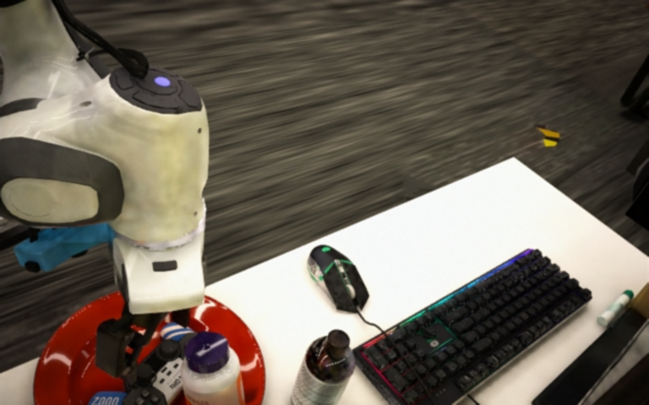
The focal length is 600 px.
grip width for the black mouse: 62 mm
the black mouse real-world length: 118 mm
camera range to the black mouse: 876 mm
